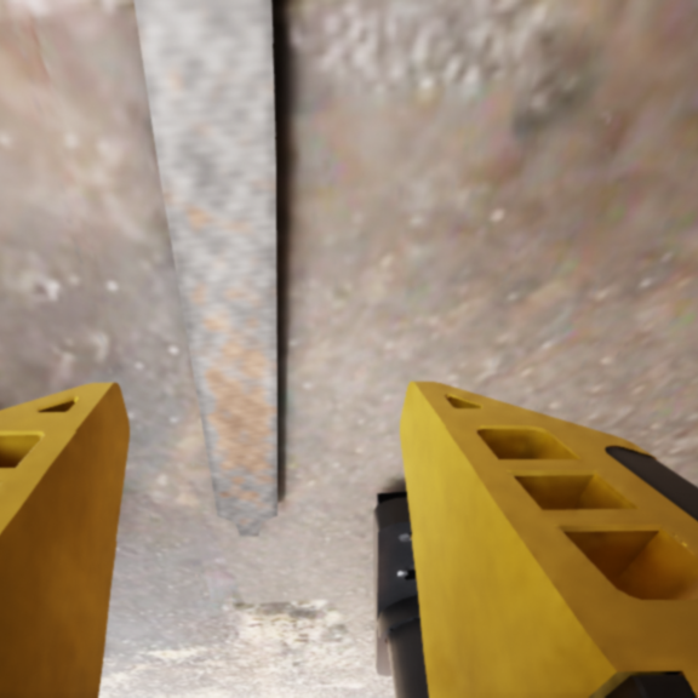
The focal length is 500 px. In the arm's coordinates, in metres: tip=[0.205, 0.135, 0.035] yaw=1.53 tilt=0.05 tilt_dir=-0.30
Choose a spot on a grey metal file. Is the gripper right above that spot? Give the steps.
Grey metal file: pixel (226, 159)
Spot straight below the gripper: (269, 278)
Offset right in the image ≈ -0.010 m
Offset up in the image ≈ 0.030 m
Image right, in the arm's axes = (cos(yaw), sin(yaw)) = (cos(1.53), sin(1.53)) = (0.041, 0.999)
Image up, in the arm's axes = (-sin(yaw), cos(yaw)) = (-0.999, 0.041)
Move = offset right × image right + offset up × image up = -0.010 × (0.041, 0.999) + 0.030 × (-0.999, 0.041) = (-0.030, -0.009) m
Target = tip + move = (0.205, 0.135) + (-0.030, -0.009) = (0.175, 0.126) m
Distance to move = √((-0.030)² + (-0.009)²) = 0.031 m
Lined up (within 0.02 m)? 0.031 ≥ 0.02, so no
